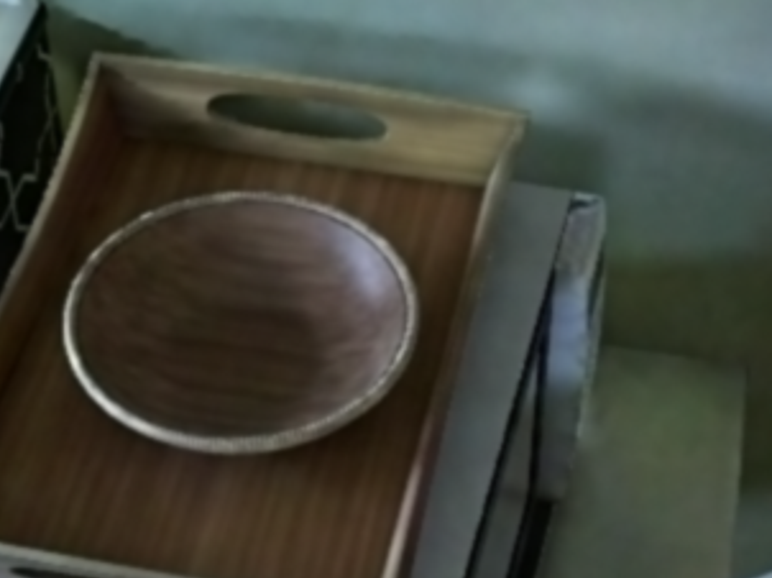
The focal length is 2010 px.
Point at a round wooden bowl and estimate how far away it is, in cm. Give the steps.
Pixel: (244, 338)
Opposite edges: (63, 323), (419, 323)
Apparent span = 419 − 63 = 356 px
True span ≈ 25.2 cm
Distance = focal length × true span / apparent span = 2010 × 25.2 / 356 = 142.3 cm
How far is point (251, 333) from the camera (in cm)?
147.9
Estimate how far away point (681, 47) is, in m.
1.636
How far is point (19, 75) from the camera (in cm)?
170.8
